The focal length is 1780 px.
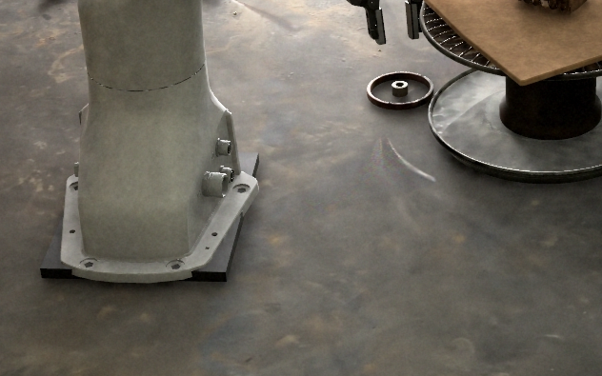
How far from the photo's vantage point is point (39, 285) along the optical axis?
1.609 m

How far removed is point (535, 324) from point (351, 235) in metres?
0.214

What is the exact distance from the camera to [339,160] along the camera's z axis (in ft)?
5.762

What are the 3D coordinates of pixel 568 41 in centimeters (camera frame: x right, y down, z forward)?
(24.4, -13.4, 162.9)

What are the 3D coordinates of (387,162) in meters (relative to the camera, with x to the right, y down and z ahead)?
(0.085, -0.025, 1.747)

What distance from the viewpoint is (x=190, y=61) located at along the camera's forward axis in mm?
1606

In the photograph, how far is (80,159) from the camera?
64.20 inches

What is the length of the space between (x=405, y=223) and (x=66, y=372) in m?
0.355

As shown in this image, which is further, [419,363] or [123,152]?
[123,152]

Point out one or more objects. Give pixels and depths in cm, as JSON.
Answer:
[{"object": "brown ring", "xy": [392, 105], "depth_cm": 182.7}]

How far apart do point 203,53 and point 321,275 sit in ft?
0.757

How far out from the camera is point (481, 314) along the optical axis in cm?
152.9

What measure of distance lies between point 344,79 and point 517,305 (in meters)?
0.439

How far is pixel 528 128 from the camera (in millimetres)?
1722

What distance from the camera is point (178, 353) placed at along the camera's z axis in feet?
4.957

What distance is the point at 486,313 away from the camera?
153.0 cm

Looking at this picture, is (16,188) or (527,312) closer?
(527,312)

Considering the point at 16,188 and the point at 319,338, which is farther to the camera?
the point at 16,188
